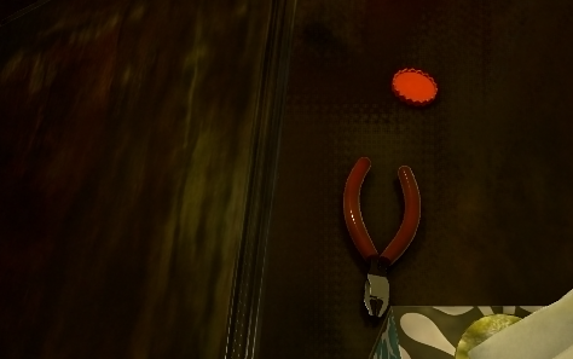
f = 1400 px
Estimate the camera's range to the side cutters at pixel (x=369, y=254).
Options: 34 inches | 8 inches | 16 inches
Answer: 34 inches
camera to the point at (x=200, y=82) distance pls
Options: 40 inches | 96 inches | 62 inches | 25 inches
Answer: 40 inches
For the log: distance between the side cutters at pixel (x=369, y=254) and the point at (x=380, y=340)?
Options: 4 inches | 7 inches | 17 inches | 11 inches
Answer: 7 inches
